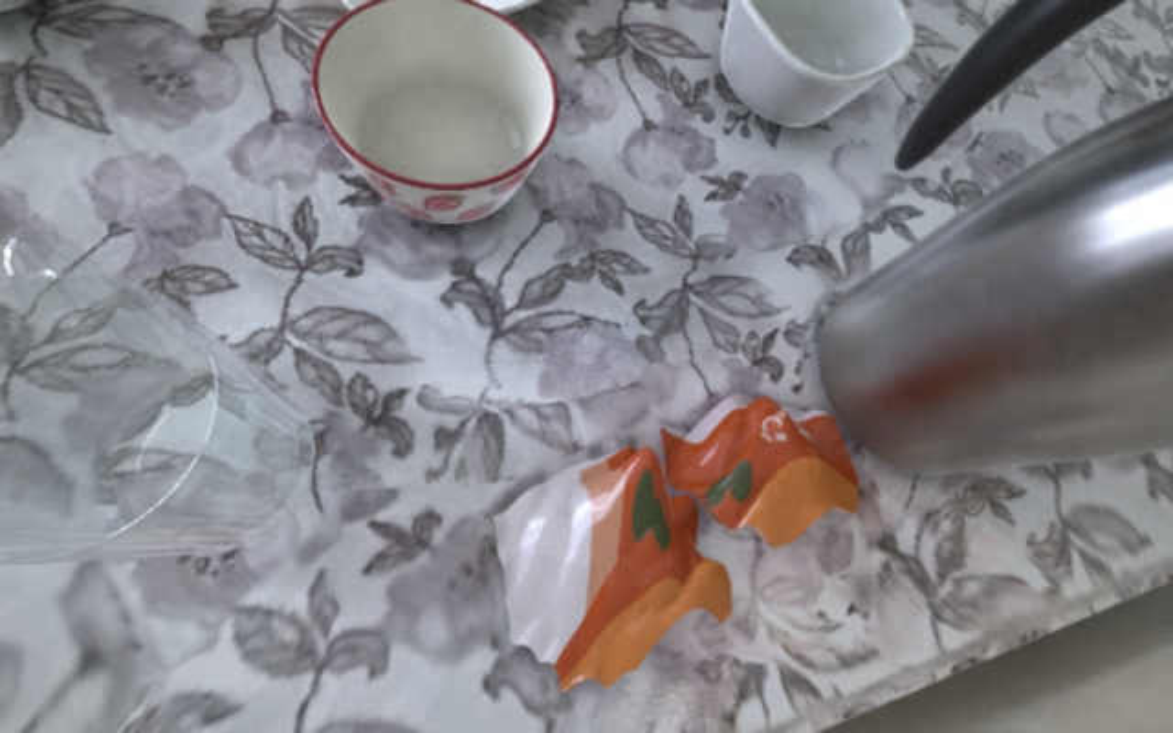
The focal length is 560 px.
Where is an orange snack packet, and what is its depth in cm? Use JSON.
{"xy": [600, 536], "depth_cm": 25.5}
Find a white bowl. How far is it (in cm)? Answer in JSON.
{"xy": [486, 88], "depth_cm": 32.4}
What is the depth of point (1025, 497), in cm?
34.1
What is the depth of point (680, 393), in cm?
31.3
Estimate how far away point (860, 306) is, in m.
0.305
